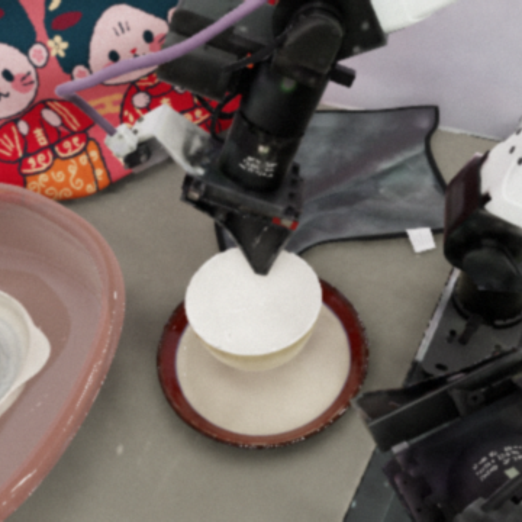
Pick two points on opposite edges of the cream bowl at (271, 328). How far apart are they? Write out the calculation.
True size ≈ 11.6 cm
Opposite edges: (185, 305), (318, 313)
Size in the image = √((318 - 185)² + (313 - 305)²) = 133 px
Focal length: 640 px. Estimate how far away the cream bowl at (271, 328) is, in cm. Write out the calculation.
Depth = focal length · true size / size in the image = 640 · 11.6 / 133 = 55.8 cm
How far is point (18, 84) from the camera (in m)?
0.742
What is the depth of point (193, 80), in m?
0.462
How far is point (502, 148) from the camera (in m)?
0.493
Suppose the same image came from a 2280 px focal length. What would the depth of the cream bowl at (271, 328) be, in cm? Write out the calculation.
Depth = focal length · true size / size in the image = 2280 · 11.6 / 133 = 198.9 cm
